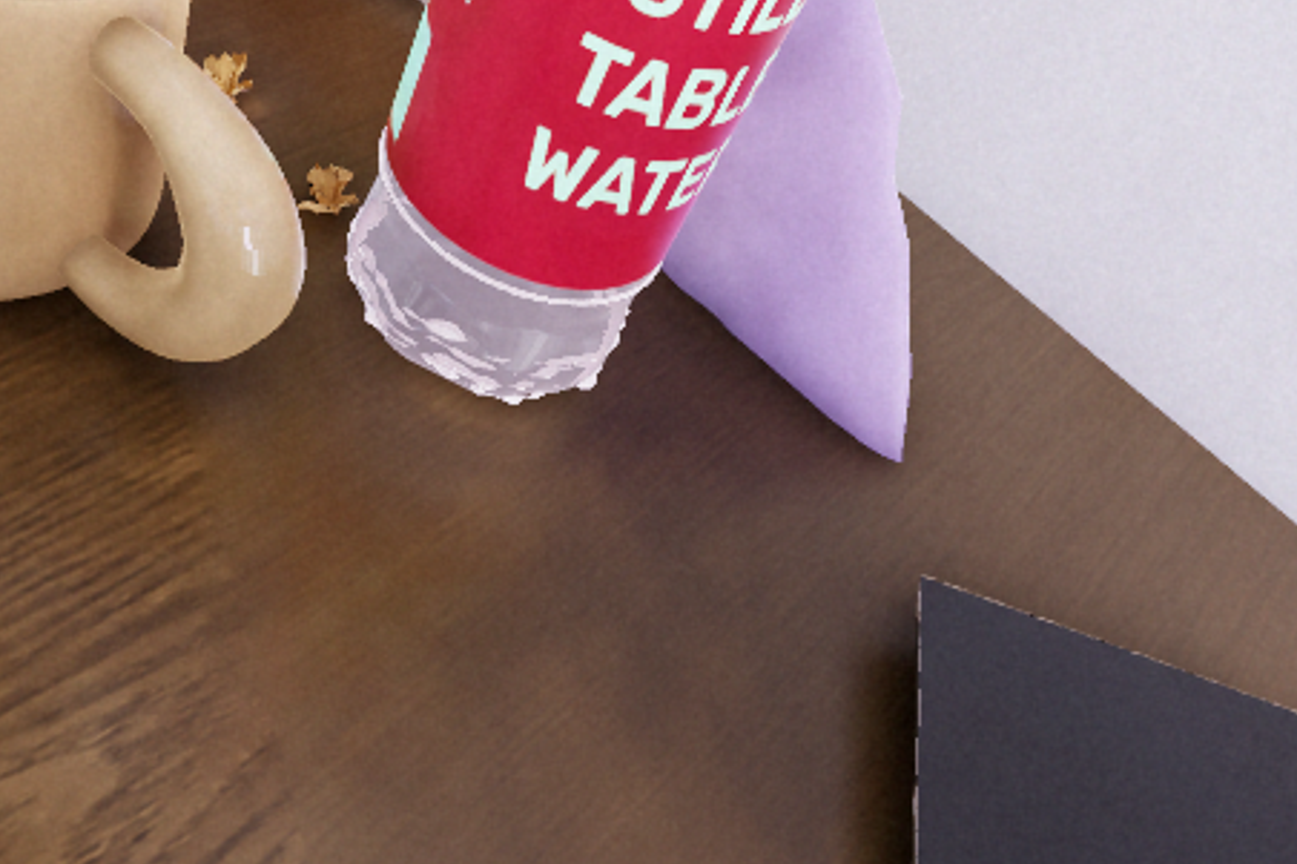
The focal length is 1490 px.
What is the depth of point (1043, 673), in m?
0.35
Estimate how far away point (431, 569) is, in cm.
31.6
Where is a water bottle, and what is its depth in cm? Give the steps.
Location: (638, 70)
Endpoints: (416, 34), (699, 190)
Size in pixels = sqrt((699 - 416)^2 + (190 - 34)^2) = 323 px
Actual size: about 6.5 cm
Depth = focal length * actual size / size in pixels = 1490 * 6.5 / 323 = 30.0 cm
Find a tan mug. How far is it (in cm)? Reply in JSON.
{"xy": [10, 167], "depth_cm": 28.1}
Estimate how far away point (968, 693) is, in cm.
33.6
